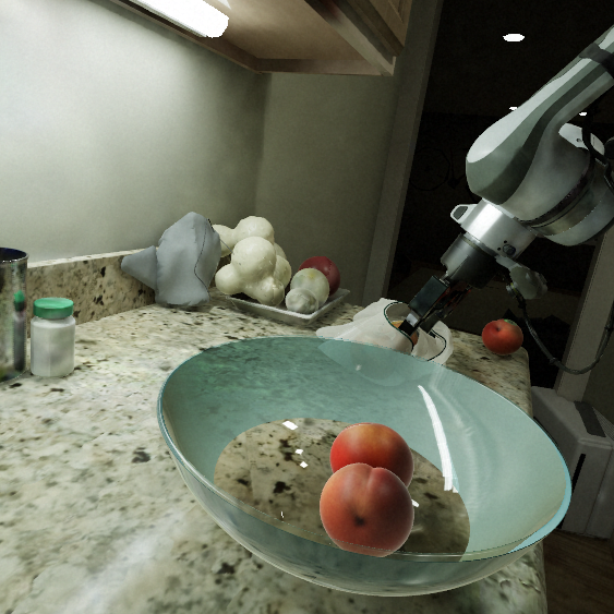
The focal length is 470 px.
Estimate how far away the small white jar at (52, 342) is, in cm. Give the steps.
Real size ≈ 7.1 cm
Opposite edges: (52, 318), (52, 378)
Size in pixels = 378 - 318 = 60 px
Distance from the camera = focal length * real size / size in pixels = 470 * 7.1 / 60 = 55.6 cm
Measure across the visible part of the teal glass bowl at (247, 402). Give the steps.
Real size ≈ 26.3 cm
Opposite edges: (157, 417), (562, 518)
Size in pixels = sqrt((562 - 157)^2 + (518 - 417)^2) = 417 px
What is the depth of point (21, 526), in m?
0.334
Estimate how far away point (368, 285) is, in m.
2.336
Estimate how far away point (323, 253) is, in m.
1.697
